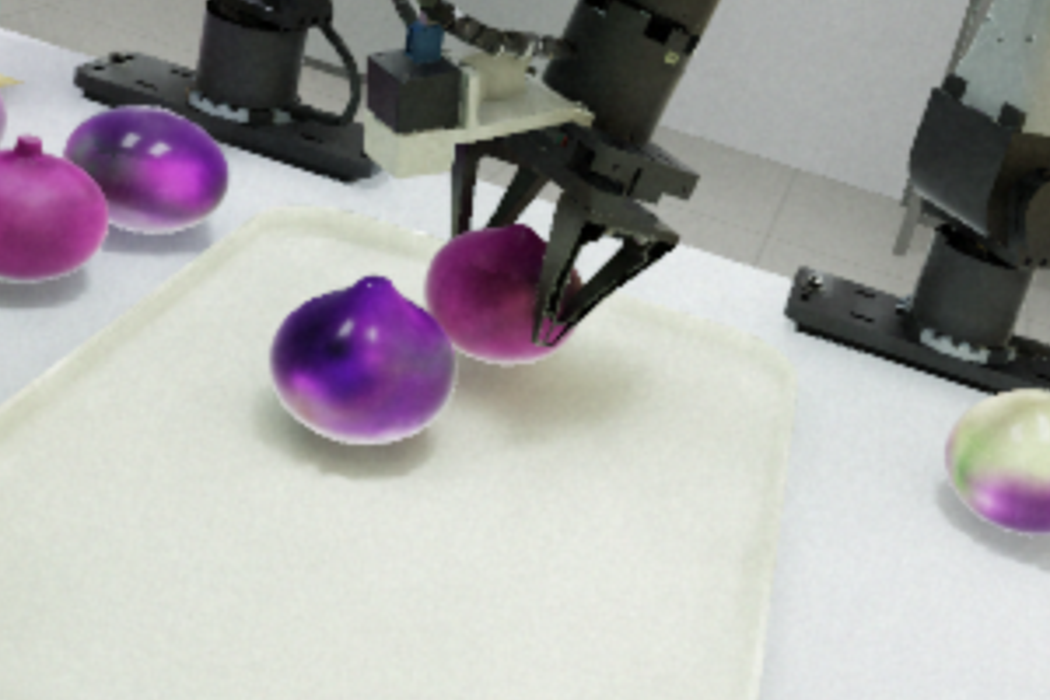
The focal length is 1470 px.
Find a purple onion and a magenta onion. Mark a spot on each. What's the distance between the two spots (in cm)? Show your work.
Purple onion: pixel (159, 152), depth ≈ 72.1 cm
Magenta onion: pixel (12, 211), depth ≈ 63.6 cm
Difference in the image plane ≈ 4.8 cm
Depth difference = 72.1 - 63.6 = 8.5 cm
Straight-line distance = sqrt(difference in the image plane^2 + depth difference^2) = sqrt(4.8^2 + 8.5^2) = 9.8 cm
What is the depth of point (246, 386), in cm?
63.2
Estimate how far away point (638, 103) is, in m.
0.641
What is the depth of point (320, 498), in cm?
56.9
